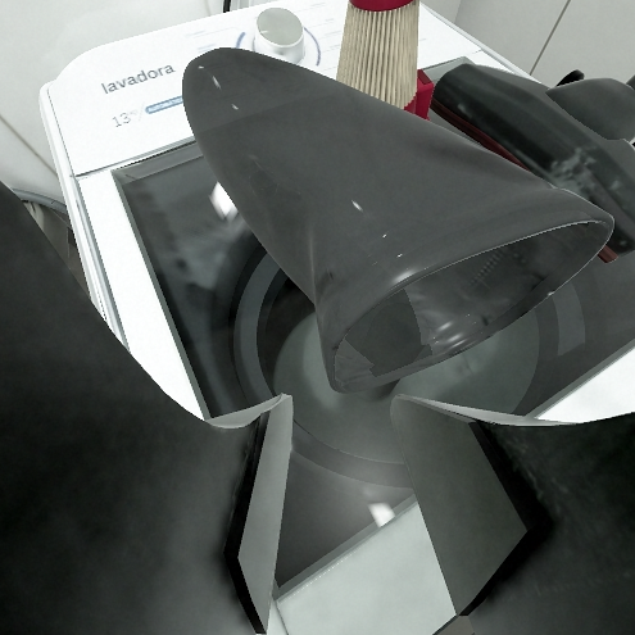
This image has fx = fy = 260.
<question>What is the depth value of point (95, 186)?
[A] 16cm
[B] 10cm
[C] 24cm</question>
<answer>C</answer>
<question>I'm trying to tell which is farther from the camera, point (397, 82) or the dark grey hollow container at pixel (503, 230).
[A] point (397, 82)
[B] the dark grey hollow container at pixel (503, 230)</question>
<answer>A</answer>
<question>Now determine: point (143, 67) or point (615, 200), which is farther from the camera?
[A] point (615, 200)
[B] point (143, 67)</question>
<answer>B</answer>
